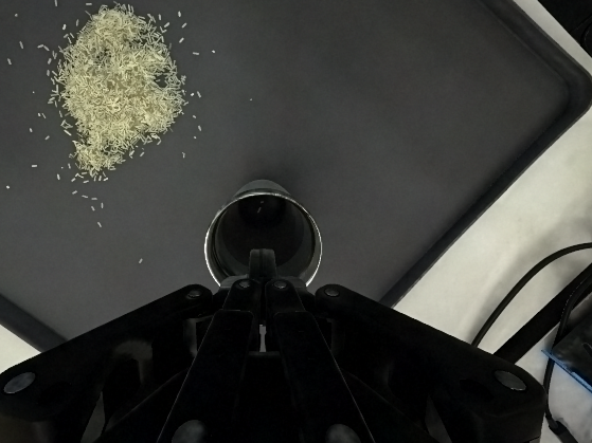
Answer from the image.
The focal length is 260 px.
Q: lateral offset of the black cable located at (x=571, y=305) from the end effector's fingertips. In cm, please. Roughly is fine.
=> 36 cm to the right
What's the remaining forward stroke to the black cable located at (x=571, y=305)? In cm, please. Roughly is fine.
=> 14 cm
